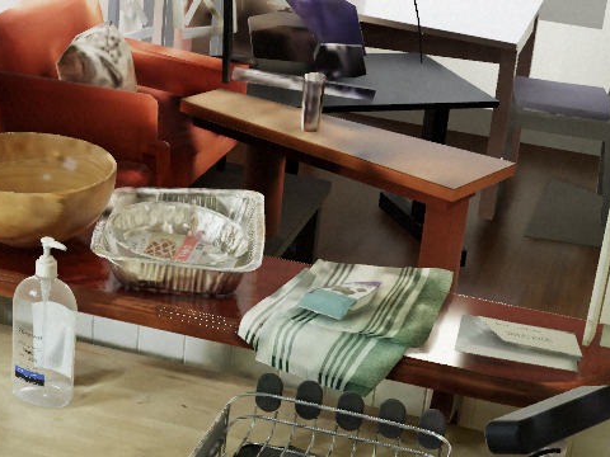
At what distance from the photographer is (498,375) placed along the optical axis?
2.15 m

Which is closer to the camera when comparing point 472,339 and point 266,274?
point 472,339

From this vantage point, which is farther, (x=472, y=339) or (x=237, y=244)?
(x=237, y=244)

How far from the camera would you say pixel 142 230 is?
2445 mm

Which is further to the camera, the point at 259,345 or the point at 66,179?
the point at 66,179

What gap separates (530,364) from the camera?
7.177 feet

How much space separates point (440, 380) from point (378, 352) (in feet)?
0.33

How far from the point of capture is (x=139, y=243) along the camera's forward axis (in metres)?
2.41

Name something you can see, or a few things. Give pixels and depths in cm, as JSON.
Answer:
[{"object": "booklet", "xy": [500, 340], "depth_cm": 224.7}, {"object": "wooden bowl", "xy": [38, 189], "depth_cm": 252.5}, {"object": "metal dish rack", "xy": [427, 434], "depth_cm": 207.4}, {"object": "snack packet", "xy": [332, 302], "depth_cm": 221.0}, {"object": "clear pump bottle", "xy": [38, 370], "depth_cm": 221.3}]

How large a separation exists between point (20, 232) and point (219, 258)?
324 mm

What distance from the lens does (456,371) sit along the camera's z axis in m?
2.15

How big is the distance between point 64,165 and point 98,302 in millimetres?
354

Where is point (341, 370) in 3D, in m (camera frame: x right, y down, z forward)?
(0.053, 0.208, 2.162)

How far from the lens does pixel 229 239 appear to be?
2430 mm

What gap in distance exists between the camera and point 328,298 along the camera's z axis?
2.22 metres

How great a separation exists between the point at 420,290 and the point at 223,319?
0.33 m

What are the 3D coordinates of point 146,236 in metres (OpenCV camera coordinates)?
(-0.262, 0.014, 2.436)

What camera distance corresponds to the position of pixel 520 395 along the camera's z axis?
2134 mm
